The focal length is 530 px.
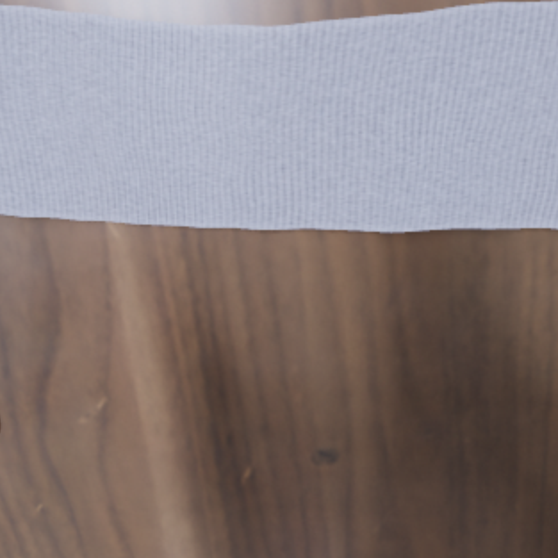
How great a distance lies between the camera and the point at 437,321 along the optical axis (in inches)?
6.09

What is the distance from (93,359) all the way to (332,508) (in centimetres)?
9.1

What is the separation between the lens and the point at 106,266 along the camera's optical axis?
149 mm

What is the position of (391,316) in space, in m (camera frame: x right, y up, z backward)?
(0.032, -0.011, -0.154)

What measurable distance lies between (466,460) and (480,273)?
61mm

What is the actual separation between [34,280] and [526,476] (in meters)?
0.163

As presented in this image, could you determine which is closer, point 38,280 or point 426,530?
point 38,280

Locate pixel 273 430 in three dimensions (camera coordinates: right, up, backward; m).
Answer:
(-0.002, -0.048, -0.165)

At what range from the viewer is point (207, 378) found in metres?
0.160

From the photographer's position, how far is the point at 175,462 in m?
0.168

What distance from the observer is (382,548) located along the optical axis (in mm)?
178

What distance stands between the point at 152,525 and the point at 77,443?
0.039 m

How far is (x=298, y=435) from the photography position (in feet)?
0.543

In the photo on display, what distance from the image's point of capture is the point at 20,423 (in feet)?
0.539

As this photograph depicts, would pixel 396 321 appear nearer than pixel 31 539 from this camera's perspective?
Yes

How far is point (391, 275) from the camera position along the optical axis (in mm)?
151

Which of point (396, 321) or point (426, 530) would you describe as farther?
point (426, 530)
